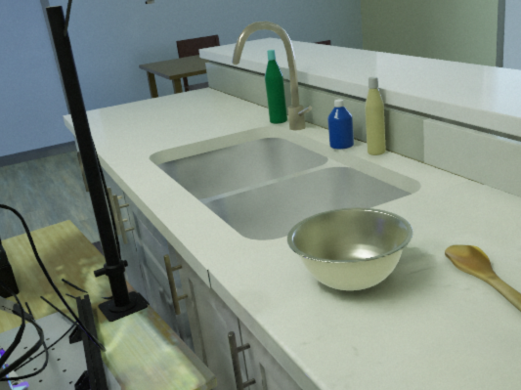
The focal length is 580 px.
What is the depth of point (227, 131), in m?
1.88
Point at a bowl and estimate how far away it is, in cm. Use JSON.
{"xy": [323, 240], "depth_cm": 100.7}
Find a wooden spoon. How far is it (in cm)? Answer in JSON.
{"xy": [476, 264], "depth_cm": 93.7}
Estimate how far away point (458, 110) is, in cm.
126.1
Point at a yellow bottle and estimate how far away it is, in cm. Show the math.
Location: (377, 148)
Opposite edges: (372, 77), (376, 155)
Size in pixels = sqrt((376 - 372)^2 + (155 - 77)^2) = 78 px
True size: about 20.1 cm
Depth = focal length * true size / size in pixels = 580 * 20.1 / 78 = 149.5 cm
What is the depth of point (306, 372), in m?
0.74
